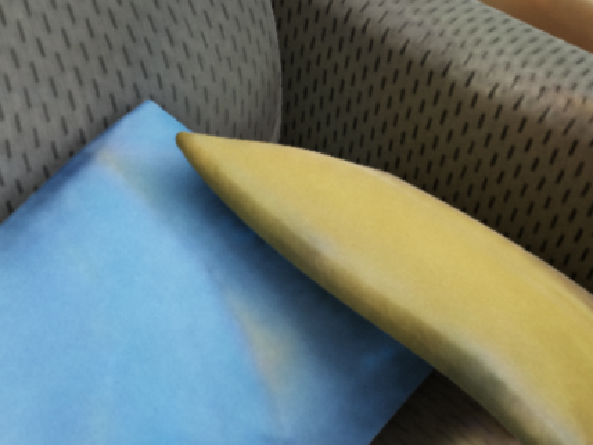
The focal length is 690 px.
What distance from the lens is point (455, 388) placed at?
1.632ft

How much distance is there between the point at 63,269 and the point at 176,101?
0.166 meters

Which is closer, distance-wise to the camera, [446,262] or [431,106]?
[446,262]

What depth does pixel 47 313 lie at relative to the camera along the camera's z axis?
13.33 inches

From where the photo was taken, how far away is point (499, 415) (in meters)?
0.331

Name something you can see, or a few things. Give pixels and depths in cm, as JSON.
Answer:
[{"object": "yellow cushion", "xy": [543, 386], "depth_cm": 33.5}]

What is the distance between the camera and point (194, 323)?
14.55 inches

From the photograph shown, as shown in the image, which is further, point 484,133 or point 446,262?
point 484,133

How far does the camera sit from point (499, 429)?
479 mm

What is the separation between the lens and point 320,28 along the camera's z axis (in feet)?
1.805

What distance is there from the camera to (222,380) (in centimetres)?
36.4

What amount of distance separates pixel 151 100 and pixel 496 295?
0.250 meters

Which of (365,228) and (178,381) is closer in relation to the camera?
(178,381)

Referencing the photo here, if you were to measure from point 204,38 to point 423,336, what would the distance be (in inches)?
10.26

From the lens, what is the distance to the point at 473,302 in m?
0.368

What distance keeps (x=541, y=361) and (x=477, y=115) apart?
0.208 metres

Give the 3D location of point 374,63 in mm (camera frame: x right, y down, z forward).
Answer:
(58, -120, 532)

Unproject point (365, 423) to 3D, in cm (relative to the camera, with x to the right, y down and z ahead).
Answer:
(4.1, 12.2, 42.1)
